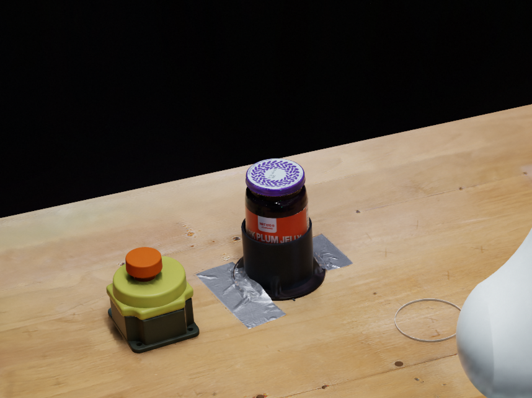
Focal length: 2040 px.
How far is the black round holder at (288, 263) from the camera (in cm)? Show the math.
Real size: about 8.9 cm
Opposite edges: (238, 260), (315, 258)
Size in the image = sqrt((315 - 238)^2 + (260 - 258)^2) = 77 px
Distance = focal length * real size / size in the image = 2040 * 8.9 / 77 = 235.8 cm
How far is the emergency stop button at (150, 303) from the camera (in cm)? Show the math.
Real size: about 11.1 cm
Opposite edges: (134, 248), (163, 346)
Size in the image = sqrt((163 - 134)^2 + (346 - 248)^2) = 102 px
Distance = focal length * real size / size in the image = 2040 * 11.1 / 102 = 222.0 cm
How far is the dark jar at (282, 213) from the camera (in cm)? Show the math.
Real size: about 7.1 cm
Opposite edges: (245, 215), (308, 213)
Size in the image = sqrt((308 - 245)^2 + (215 - 213)^2) = 63 px
Distance = focal length * real size / size in the image = 2040 * 7.1 / 63 = 229.9 cm
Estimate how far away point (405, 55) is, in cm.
285.7
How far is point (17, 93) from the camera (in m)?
2.651
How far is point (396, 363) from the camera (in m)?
2.219
